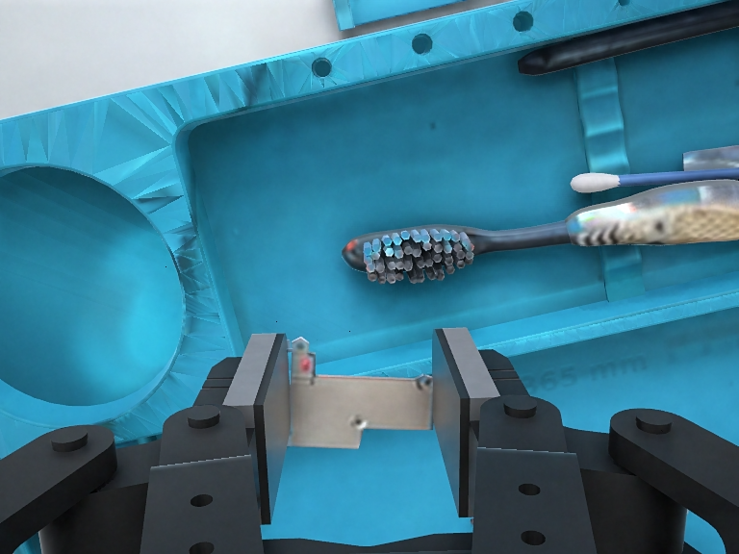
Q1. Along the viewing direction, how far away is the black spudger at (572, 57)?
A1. 18.4 centimeters

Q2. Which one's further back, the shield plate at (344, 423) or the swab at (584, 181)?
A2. The swab

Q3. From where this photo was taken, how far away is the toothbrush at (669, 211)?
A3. 18.8 centimeters

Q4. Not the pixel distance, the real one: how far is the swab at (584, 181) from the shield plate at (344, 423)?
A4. 8.9 centimeters

